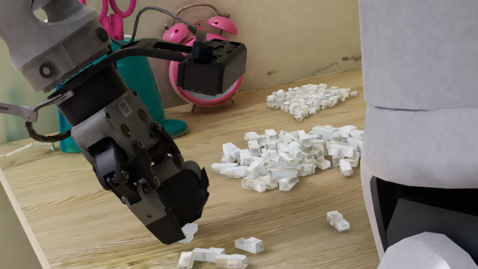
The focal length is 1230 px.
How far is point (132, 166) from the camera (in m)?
0.991
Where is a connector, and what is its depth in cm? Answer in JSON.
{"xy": [350, 152], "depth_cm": 115.7}
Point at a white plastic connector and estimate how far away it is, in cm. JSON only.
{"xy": [252, 244], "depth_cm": 99.9}
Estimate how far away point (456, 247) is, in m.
0.646
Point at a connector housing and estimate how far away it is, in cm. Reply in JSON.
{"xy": [281, 171], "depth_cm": 112.8}
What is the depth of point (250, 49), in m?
1.445
